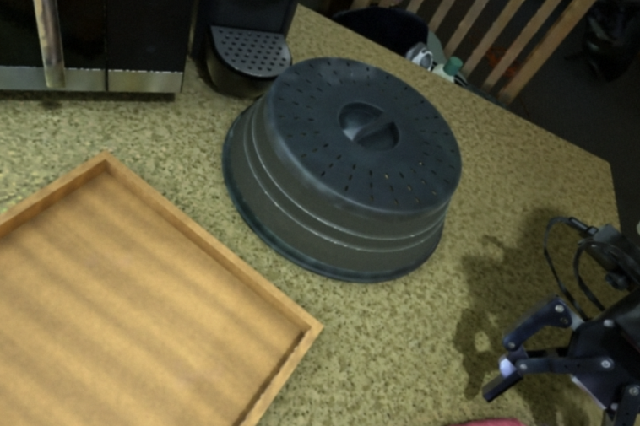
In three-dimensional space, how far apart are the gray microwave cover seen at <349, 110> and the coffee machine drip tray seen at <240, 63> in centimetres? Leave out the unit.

12.7

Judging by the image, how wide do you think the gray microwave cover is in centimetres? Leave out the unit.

23.8

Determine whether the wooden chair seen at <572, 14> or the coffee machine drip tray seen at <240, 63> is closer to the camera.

coffee machine drip tray

